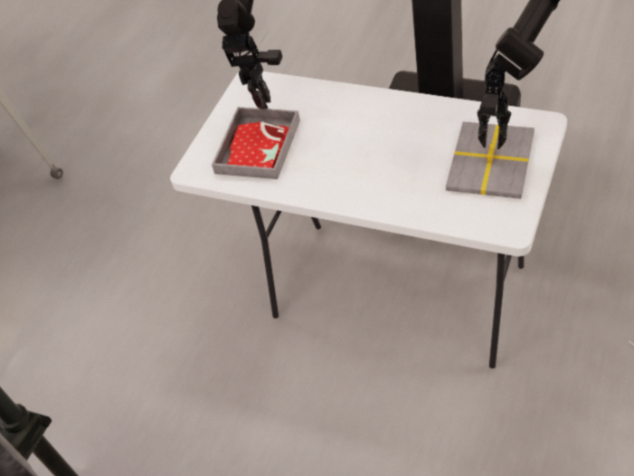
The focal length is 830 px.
Q: Looking at this photo, what's the depth of the point at (519,62)?
A: 2.38 meters
Q: Tell me the distance between the camera and the box located at (217,164).
A: 2.74 meters
Q: Which one is deeper in the image, the point at (596,361) or the point at (498,87)?
A: the point at (596,361)
Q: Compute the depth of the point at (56,366) in camera coordinates.
A: 3.30 meters
